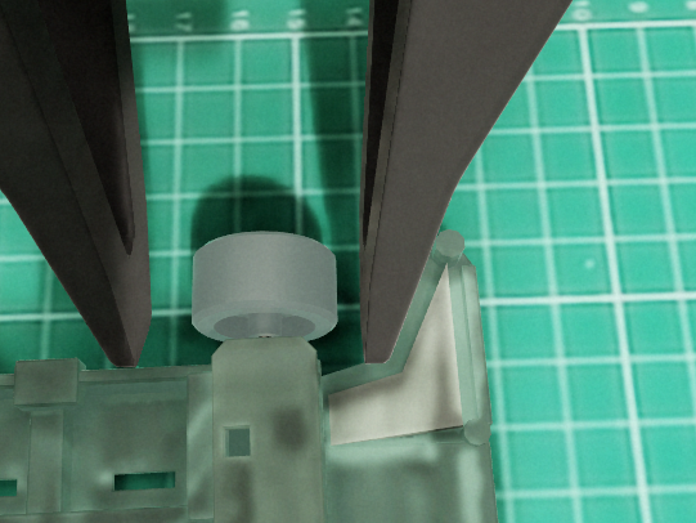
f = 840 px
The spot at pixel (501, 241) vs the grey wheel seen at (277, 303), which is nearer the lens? the grey wheel seen at (277, 303)
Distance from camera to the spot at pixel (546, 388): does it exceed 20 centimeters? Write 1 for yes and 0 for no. 0
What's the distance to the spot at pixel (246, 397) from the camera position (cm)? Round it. 11 centimeters
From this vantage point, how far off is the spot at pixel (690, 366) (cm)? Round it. 13 centimeters
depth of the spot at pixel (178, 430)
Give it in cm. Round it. 12 centimeters
